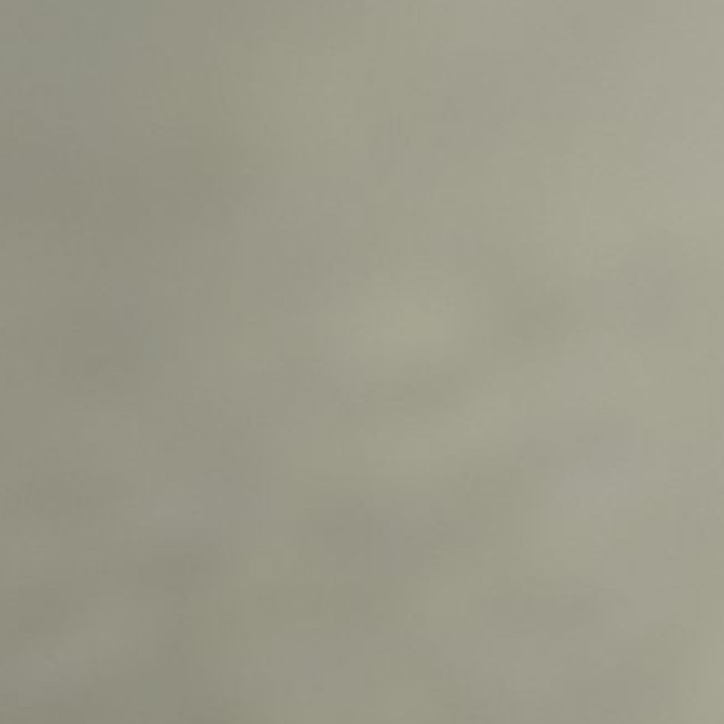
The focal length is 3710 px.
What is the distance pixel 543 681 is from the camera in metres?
4.215

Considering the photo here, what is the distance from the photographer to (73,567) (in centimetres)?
385.9

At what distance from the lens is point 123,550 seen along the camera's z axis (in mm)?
3878

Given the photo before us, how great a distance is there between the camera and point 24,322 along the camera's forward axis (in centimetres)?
370.7

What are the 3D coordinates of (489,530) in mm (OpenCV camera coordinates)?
(140, 186, 4086)

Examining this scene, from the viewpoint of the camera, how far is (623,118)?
154.71 inches

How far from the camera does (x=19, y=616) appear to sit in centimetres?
385.5

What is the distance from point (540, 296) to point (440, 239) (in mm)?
152

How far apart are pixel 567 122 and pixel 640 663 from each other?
2.334 feet

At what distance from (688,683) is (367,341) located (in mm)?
682

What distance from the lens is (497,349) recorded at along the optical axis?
3985 mm

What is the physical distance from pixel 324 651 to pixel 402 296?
0.424 meters

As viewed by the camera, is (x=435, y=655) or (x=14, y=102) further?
(x=435, y=655)

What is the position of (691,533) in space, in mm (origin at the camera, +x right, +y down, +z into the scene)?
(375, 195, 4220)

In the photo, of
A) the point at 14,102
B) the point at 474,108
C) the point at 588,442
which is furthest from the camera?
the point at 588,442

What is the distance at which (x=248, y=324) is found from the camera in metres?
3.828

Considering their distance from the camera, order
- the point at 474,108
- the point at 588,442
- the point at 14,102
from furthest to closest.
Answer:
1. the point at 588,442
2. the point at 474,108
3. the point at 14,102

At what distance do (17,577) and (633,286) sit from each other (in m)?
0.745

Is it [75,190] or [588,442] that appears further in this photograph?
[588,442]

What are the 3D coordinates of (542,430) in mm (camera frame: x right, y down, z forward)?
(197, 75, 4060)

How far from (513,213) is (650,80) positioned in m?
0.202

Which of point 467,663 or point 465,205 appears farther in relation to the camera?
point 467,663

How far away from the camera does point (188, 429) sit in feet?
12.631
